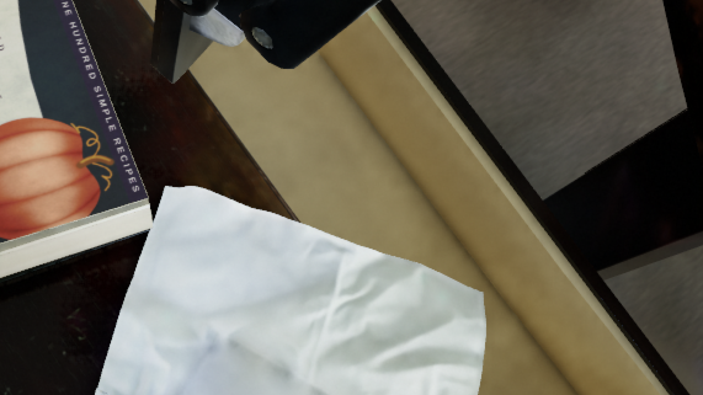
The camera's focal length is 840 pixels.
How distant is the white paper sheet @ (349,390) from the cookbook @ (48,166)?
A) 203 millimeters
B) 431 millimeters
A
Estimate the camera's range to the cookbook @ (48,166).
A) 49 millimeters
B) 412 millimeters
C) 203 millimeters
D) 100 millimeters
B
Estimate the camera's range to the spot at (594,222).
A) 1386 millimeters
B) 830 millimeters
B
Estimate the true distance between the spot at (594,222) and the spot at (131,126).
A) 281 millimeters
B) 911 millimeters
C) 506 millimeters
C
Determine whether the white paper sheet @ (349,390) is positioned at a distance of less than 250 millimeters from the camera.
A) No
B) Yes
A
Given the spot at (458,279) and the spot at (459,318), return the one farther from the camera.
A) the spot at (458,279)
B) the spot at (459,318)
A
